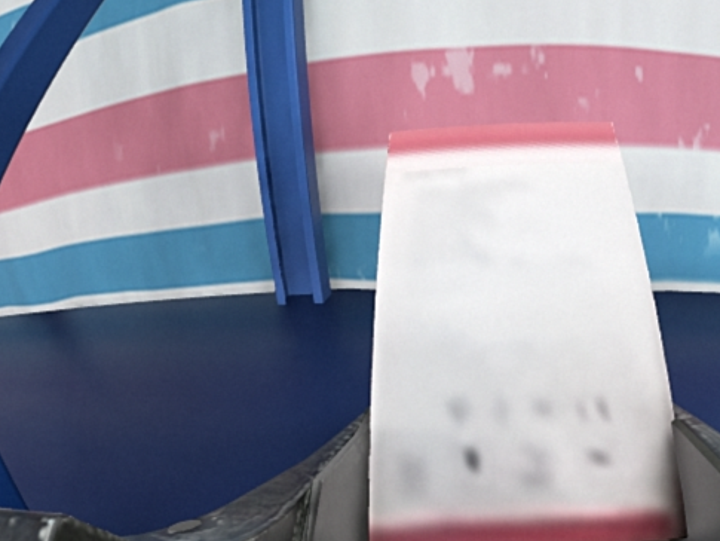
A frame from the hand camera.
When the point at (410, 421) and the point at (699, 66) are compared by camera distance, the farther is the point at (699, 66).
When the point at (636, 402) and the point at (386, 40) are compared by camera distance, the farther is the point at (386, 40).
When the white box at (496, 342) and the point at (8, 75) are compared by camera distance, the farther is the point at (8, 75).
